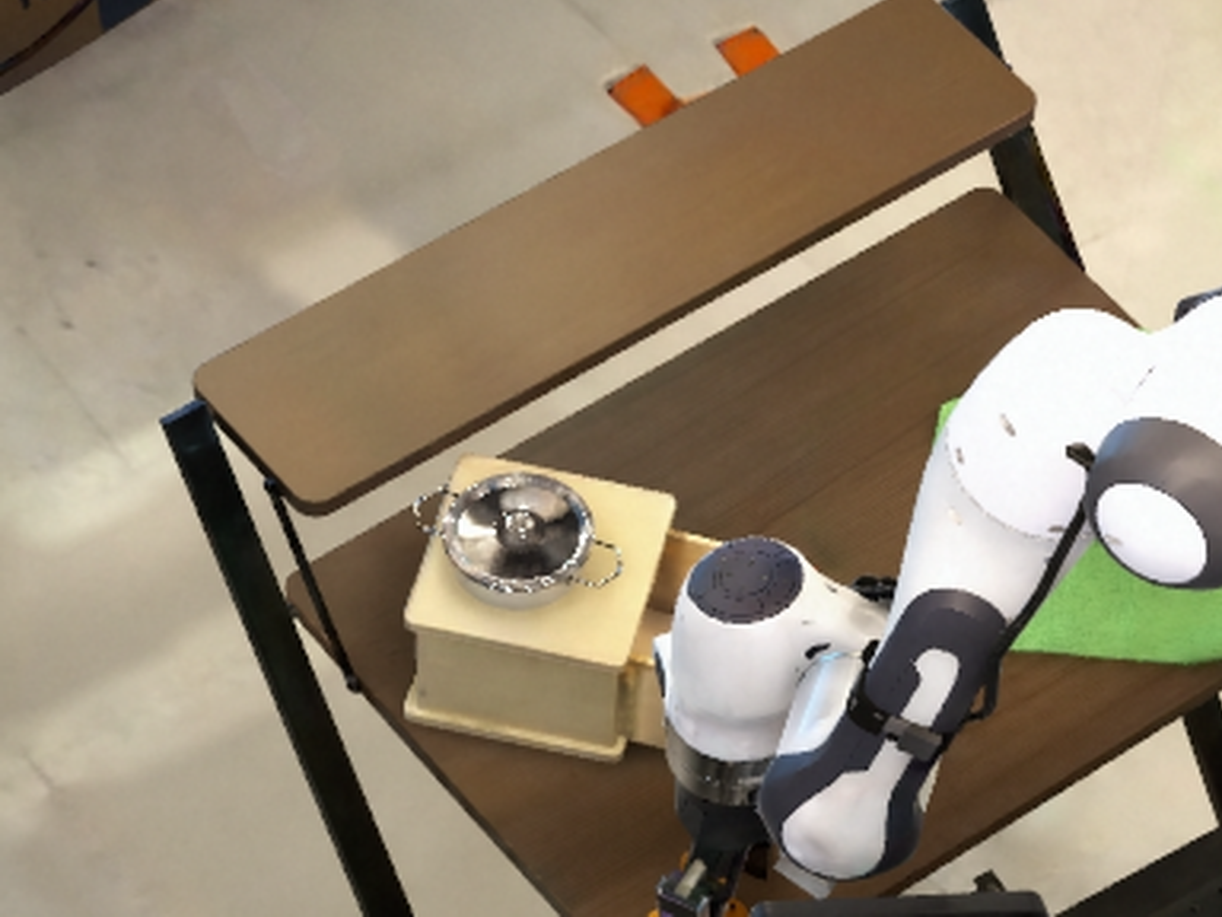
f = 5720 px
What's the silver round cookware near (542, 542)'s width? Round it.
It's about 0.1 meters across.

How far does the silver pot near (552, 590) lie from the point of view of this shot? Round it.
About 3.7 meters.

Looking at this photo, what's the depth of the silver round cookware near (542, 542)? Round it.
Close to 3.7 meters.

